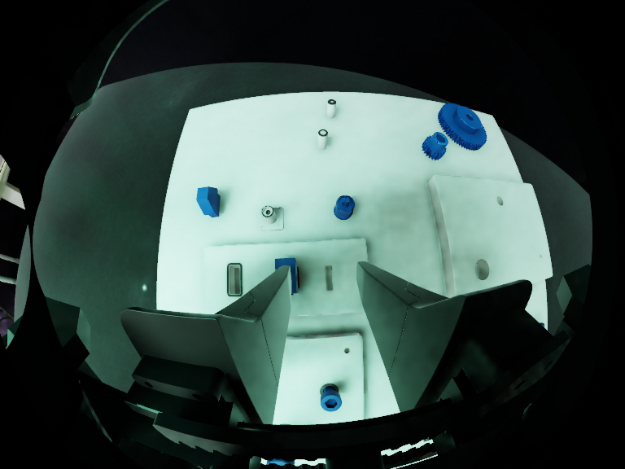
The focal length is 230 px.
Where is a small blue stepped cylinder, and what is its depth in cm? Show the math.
Position in the image: (345, 210)
Endpoints: (340, 219), (349, 195)
Size in pixels = sqrt((349 - 340)**2 + (219 - 195)**2) = 26 px
Real size ~ 1.9 cm
Depth = focal length * real size / size in pixels = 230 * 1.9 / 26 = 16.8 cm
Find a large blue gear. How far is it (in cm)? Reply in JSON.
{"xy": [467, 138], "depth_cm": 18.0}
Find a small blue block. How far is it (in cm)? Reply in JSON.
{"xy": [208, 195], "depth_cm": 14.5}
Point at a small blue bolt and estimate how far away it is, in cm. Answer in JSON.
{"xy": [330, 405], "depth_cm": 11.0}
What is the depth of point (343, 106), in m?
0.20
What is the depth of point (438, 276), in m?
0.15
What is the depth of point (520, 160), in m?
0.20
